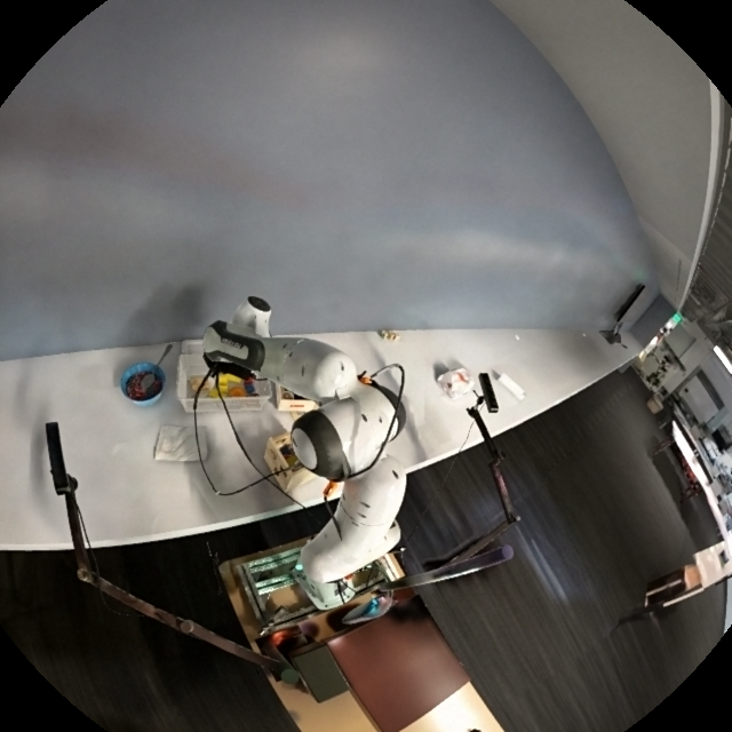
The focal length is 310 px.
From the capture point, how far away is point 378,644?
673 millimetres

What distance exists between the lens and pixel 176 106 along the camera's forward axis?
505 millimetres

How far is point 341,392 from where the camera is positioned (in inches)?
19.84

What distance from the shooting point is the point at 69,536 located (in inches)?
19.41

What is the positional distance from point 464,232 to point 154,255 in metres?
1.35

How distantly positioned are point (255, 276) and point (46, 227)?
812mm

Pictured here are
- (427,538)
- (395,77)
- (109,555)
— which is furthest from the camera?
(427,538)

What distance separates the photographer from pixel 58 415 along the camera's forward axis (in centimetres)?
69.2

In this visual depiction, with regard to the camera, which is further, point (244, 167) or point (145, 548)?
point (145, 548)

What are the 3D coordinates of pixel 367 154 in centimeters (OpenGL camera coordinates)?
(0.6, 72.2, -88.6)

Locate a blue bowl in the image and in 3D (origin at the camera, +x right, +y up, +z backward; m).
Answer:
(133, 368), at (-0.846, -0.010, -0.901)

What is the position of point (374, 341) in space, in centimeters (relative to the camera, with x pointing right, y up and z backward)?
(4.5, 13.0, -162.6)

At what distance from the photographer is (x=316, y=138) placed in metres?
0.77

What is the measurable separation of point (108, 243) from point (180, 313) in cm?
41.3

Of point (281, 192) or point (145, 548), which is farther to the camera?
point (145, 548)

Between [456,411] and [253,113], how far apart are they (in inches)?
58.93

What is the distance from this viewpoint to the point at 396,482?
1.530 ft

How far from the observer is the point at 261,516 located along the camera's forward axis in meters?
0.86
